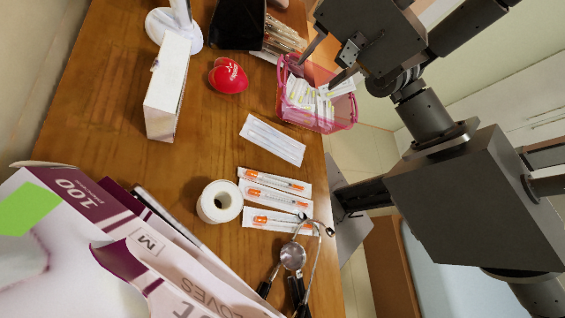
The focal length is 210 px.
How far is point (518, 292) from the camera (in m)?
0.52
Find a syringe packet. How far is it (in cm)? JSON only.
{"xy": [266, 198], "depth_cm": 36.5}
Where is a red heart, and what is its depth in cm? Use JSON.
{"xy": [222, 73], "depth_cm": 37.0}
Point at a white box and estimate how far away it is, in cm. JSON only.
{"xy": [163, 116], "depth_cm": 25.9}
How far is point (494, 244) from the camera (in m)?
0.48
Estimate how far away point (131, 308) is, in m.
0.11
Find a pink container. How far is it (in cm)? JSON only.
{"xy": [285, 109], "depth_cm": 41.2}
